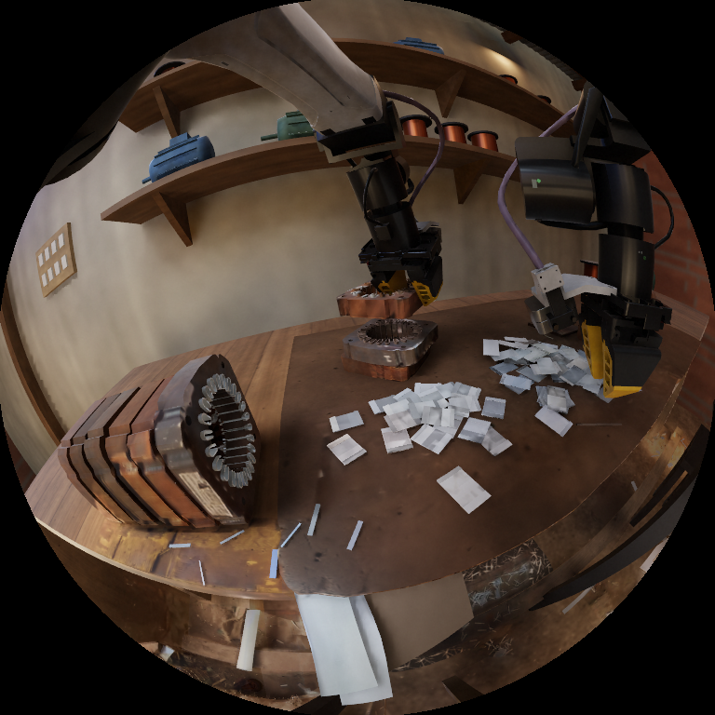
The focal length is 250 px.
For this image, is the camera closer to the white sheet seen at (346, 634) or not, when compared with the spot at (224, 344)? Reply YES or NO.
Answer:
YES
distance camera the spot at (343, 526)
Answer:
160mm
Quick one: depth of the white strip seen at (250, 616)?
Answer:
423mm
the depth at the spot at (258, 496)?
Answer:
195mm
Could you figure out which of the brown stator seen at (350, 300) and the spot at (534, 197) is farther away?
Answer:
the brown stator seen at (350, 300)
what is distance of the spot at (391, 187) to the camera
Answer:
211mm
